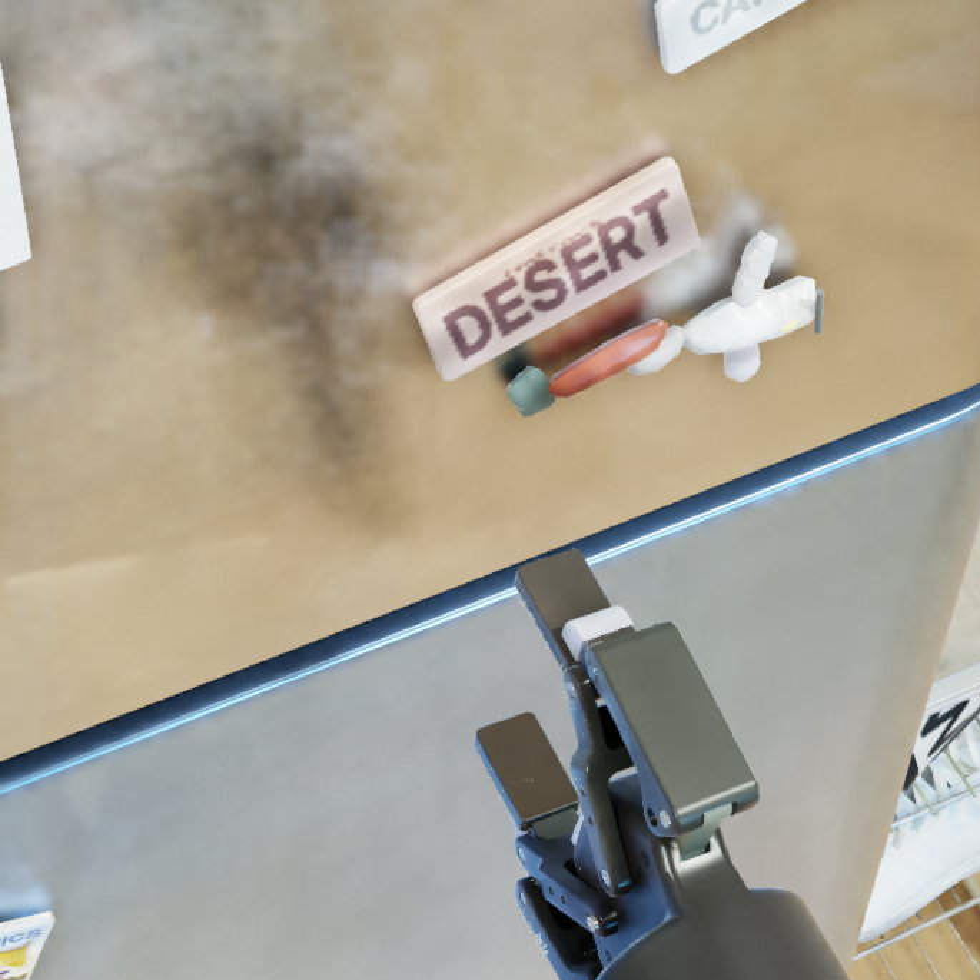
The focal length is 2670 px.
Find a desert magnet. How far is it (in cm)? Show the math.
Location: (665, 231)
Endpoints: (426, 342), (688, 198)
Apparent size = sqrt((688 - 426)^2 + (342 - 198)^2) = 299 px
True size ≈ 8.6 cm
Depth = focal length * true size / apparent size = 2670 * 8.6 / 299 = 76.8 cm
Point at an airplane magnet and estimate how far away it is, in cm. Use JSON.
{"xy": [528, 391], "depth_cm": 80.5}
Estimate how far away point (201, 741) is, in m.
0.893
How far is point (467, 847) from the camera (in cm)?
104.9
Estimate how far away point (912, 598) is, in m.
1.059
